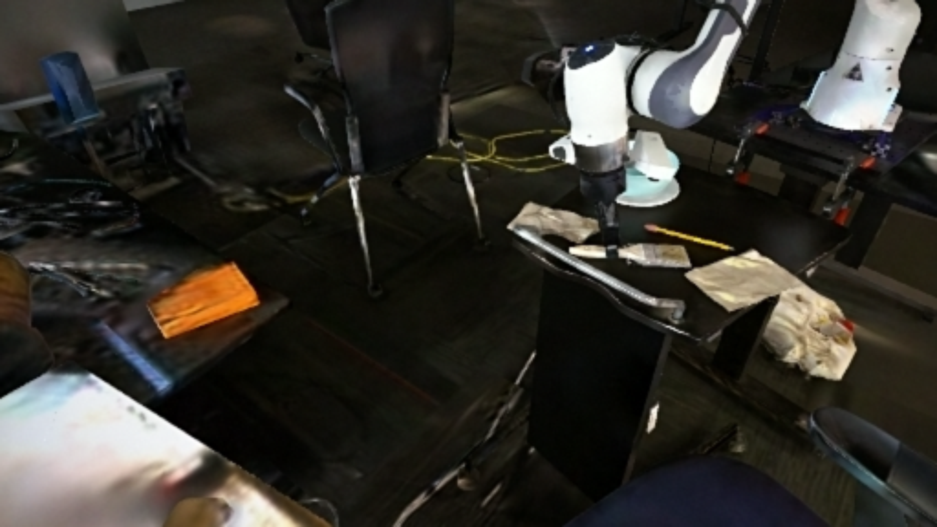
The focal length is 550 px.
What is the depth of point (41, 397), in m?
0.69
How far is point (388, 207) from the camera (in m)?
2.48
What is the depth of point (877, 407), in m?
1.57
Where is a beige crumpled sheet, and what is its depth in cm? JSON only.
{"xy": [540, 215], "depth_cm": 108.8}
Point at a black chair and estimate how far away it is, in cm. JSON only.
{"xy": [374, 141], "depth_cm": 184.4}
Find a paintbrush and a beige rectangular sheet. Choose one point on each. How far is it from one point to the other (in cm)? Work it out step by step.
Paintbrush: at (678, 253), depth: about 97.5 cm
Beige rectangular sheet: at (727, 280), depth: about 92.4 cm
Difference in the image plane: about 7.9 cm
Depth difference = 97.5 - 92.4 = 5.1 cm
Distance = sqrt(difference in the image plane^2 + depth difference^2) = sqrt(7.9^2 + 5.1^2) = 9.4 cm
